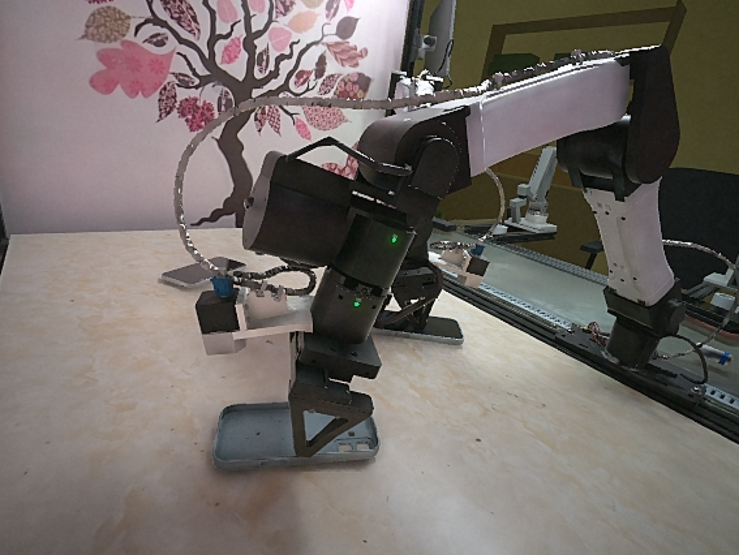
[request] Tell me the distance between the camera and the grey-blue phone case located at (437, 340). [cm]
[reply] About 57.9 centimetres from the camera.
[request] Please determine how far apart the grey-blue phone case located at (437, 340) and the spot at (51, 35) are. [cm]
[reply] ~93.0 centimetres
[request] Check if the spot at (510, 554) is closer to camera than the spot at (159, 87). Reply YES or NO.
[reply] YES
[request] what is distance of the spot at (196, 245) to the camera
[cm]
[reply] Somewhere near 84.5 centimetres.
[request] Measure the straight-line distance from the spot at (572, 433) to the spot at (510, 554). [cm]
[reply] Around 19.2 centimetres.
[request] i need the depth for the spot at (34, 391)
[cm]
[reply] The spot at (34, 391) sits about 37.9 centimetres away.
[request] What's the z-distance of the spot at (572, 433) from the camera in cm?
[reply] Depth: 43.0 centimetres.
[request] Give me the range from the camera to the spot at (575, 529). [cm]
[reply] Estimated at 31.6 centimetres.
